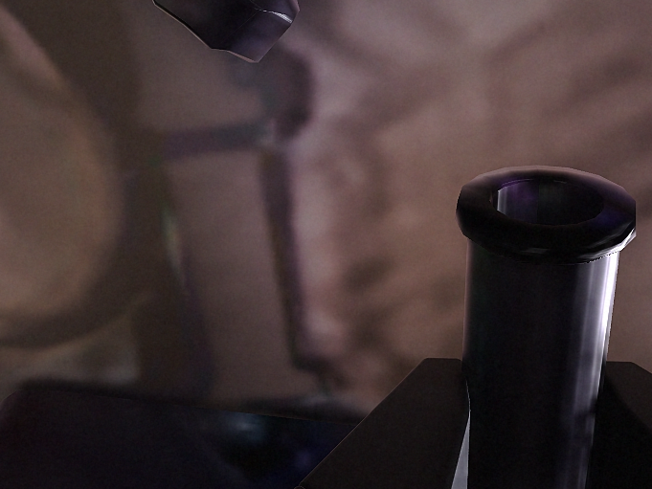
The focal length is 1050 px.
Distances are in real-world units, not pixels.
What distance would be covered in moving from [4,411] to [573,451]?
3.79 inches

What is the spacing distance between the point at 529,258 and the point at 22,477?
92 millimetres

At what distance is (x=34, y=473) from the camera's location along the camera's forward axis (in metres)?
0.149

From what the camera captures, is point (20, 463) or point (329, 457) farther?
point (20, 463)

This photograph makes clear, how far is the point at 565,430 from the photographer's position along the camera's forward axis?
95 millimetres

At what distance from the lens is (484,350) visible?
0.094 meters

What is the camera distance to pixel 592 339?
92mm

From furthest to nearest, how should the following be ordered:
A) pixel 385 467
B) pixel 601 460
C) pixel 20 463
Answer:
1. pixel 20 463
2. pixel 601 460
3. pixel 385 467

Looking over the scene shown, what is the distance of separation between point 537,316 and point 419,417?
0.013 m

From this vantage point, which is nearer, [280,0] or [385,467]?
[385,467]

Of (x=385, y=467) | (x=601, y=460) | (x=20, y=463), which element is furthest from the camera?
(x=20, y=463)

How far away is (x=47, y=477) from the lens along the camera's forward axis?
0.148 metres

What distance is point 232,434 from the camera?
159 millimetres

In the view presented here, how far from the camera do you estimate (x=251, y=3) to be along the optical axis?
0.357 feet

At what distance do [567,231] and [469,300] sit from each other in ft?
0.042

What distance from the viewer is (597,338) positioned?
9.2 centimetres

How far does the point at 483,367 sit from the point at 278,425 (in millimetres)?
72

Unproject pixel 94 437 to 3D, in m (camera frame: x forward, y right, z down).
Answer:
(0.156, -0.034, 0.029)

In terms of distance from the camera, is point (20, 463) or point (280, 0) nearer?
point (280, 0)

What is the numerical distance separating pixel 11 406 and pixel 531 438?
94 mm

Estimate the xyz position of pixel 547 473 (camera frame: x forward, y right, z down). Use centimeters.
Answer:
(9.7, 2.1, 2.1)

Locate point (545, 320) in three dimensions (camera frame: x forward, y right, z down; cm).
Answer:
(8.9, 1.9, 0.6)

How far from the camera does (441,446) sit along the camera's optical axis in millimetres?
81
